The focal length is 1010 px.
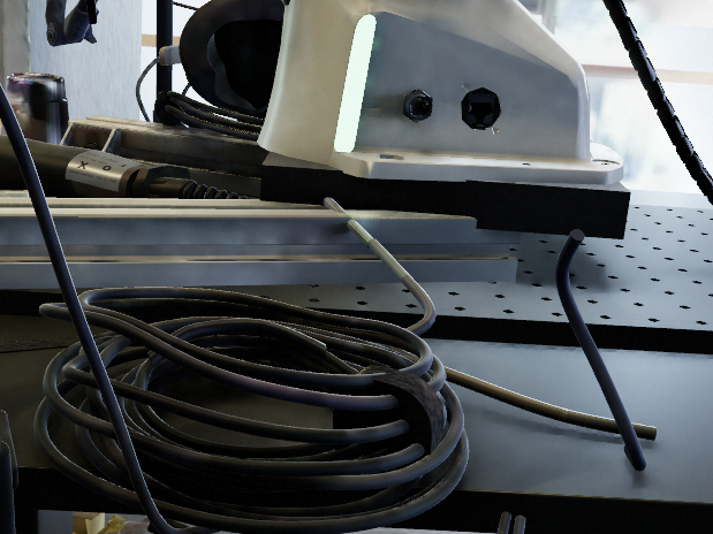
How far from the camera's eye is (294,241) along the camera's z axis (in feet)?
1.764

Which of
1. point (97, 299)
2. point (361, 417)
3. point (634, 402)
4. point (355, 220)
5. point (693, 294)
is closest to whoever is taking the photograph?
point (361, 417)

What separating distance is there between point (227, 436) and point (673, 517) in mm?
171

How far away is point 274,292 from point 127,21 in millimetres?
1339

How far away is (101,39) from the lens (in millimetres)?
1552

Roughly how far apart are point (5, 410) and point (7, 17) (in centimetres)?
84.3

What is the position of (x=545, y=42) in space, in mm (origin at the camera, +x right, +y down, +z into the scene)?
(107, -128, 578)

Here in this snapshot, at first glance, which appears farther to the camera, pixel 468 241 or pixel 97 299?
pixel 468 241

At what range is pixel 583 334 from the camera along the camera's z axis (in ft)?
1.277

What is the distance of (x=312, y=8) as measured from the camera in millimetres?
574

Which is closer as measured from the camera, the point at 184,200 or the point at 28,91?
the point at 184,200

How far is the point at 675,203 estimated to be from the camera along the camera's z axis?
0.899 meters

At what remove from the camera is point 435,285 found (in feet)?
1.839

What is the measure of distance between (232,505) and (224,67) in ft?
1.764

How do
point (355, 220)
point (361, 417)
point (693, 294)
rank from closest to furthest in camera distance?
point (361, 417) → point (355, 220) → point (693, 294)

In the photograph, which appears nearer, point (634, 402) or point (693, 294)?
point (634, 402)

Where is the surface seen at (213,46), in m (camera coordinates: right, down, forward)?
(-0.113, -0.174, 0.799)

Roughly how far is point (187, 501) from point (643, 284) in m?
0.353

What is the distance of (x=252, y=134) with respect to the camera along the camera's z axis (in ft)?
2.369

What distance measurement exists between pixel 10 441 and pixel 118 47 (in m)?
1.407

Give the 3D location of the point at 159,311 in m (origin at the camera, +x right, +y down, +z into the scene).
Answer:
(-0.099, 0.022, 0.507)

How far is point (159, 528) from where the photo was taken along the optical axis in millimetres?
311

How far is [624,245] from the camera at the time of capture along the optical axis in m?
0.682
